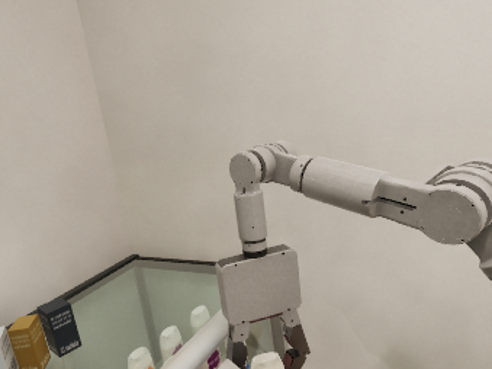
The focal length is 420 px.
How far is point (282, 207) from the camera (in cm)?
115.2
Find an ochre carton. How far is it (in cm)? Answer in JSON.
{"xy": [23, 340], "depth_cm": 87.6}
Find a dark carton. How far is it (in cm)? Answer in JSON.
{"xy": [55, 317], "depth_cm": 93.3}
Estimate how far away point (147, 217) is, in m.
1.444
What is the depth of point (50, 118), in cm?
124.2
